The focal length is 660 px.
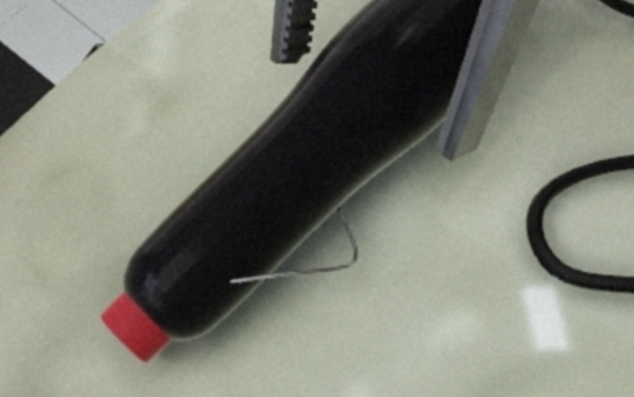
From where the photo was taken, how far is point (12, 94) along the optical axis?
2.916 ft

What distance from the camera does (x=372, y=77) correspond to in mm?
209

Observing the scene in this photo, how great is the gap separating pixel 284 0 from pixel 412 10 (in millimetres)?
42

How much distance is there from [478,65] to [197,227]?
0.087 m

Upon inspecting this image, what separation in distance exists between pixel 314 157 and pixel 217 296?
0.051 m

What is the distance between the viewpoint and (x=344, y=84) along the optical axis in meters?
0.209

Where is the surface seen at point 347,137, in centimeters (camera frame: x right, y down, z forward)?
(0.8, -1.8, 20.6)

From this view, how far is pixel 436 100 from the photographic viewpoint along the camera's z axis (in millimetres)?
217

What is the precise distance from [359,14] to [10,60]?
33.32 inches

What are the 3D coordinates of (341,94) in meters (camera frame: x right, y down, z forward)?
(0.006, -0.031, 0.208)

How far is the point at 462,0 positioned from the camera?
0.219 meters

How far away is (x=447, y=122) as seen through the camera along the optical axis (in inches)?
7.83

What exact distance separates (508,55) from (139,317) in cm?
12.4

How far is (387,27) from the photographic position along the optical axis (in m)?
0.214

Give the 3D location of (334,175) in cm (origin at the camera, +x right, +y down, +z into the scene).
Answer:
(0.5, -0.6, 20.6)

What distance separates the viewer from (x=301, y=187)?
0.659ft

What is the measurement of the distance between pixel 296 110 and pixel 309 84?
0.011 meters

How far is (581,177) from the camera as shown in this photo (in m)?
0.229
